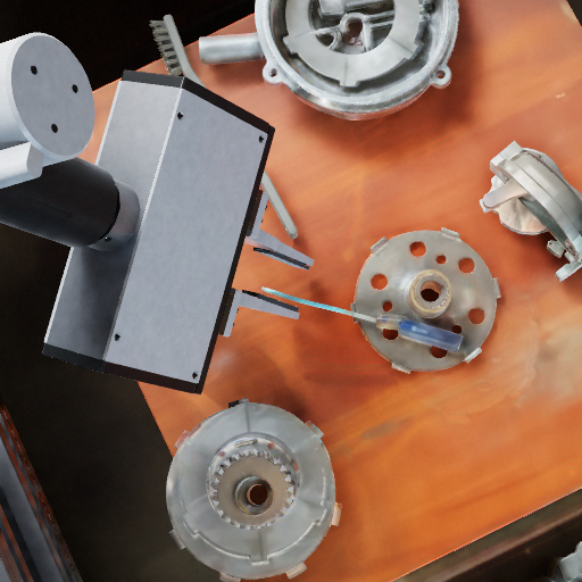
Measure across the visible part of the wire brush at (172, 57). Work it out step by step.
Physical size: about 1.5 cm
Endpoints: (164, 61), (185, 51)
Size in the image = sqrt((185 - 164)^2 + (61 - 51)^2) = 23 px
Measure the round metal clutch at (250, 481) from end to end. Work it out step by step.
Physical size: about 9.0 cm
Endpoints: (248, 406), (254, 562)
Size in the image = sqrt((254 - 248)^2 + (562 - 406)^2) = 156 px
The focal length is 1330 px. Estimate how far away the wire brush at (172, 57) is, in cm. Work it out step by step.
Depth = focal length * physical size / size in the image = 1330 * 1.5 / 23 = 86.7 cm
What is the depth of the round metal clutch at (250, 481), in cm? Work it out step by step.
Depth = focal length * physical size / size in the image = 1330 * 9.0 / 156 = 76.7 cm
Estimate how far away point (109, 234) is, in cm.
64.9
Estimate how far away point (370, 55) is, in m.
0.831
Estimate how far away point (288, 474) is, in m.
0.776
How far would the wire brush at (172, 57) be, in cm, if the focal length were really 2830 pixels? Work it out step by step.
Depth = focal length * physical size / size in the image = 2830 * 1.5 / 23 = 184.6 cm
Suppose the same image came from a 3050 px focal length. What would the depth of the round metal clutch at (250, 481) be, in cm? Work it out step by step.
Depth = focal length * physical size / size in the image = 3050 * 9.0 / 156 = 176.0 cm
